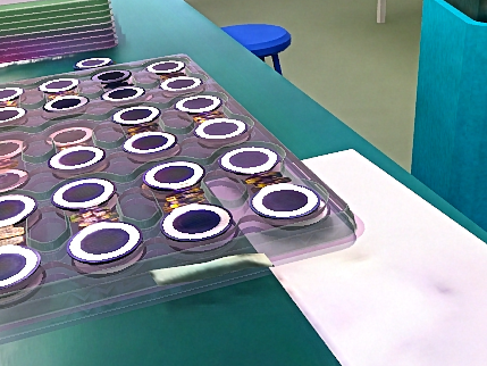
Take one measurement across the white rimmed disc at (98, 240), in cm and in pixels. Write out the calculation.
Real span: about 4.3 cm
Opposite edges: (66, 247), (141, 231)
Span in the image = sqrt((141 - 66)^2 + (247 - 231)^2) = 77 px
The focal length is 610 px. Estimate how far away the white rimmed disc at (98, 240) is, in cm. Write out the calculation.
Distance = focal length * real span / span in the image = 610 * 4.3 / 77 = 34.1 cm
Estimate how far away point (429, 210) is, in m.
0.39
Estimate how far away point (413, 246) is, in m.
0.36
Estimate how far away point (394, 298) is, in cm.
31.5
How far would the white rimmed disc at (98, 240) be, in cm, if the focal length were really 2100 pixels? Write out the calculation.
Distance = focal length * real span / span in the image = 2100 * 4.3 / 77 = 117.3 cm
